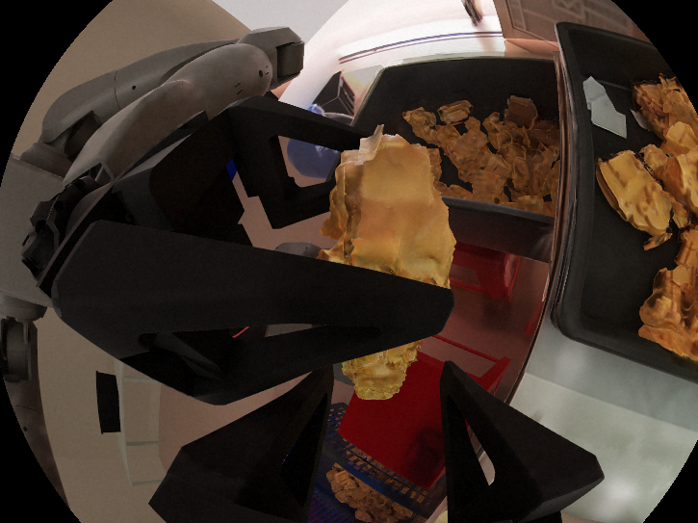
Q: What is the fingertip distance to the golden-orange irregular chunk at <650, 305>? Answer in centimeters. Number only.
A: 23.7
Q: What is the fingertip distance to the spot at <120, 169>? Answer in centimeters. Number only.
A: 19.5
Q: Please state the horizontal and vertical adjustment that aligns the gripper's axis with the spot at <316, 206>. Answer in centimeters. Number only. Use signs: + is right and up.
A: -3.6, 6.5
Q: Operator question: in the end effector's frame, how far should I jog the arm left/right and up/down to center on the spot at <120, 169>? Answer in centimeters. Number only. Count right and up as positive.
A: -16.4, 10.3
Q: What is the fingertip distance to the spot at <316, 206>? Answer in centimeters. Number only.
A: 8.2
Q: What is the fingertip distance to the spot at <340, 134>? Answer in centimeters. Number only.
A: 9.9
